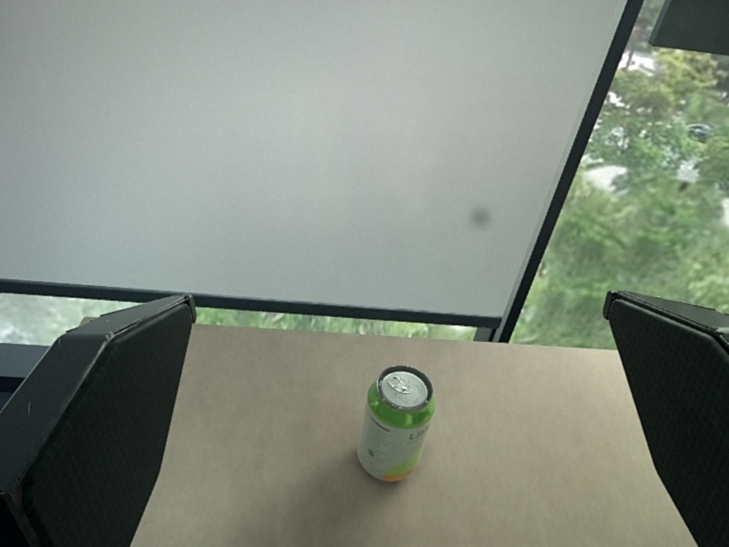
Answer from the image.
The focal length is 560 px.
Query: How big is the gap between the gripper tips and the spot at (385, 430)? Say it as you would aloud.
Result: four hundred thirty-two millimetres
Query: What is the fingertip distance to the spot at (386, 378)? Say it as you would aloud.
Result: four hundred thirty-seven millimetres
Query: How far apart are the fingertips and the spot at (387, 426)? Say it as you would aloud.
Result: four hundred twenty-seven millimetres
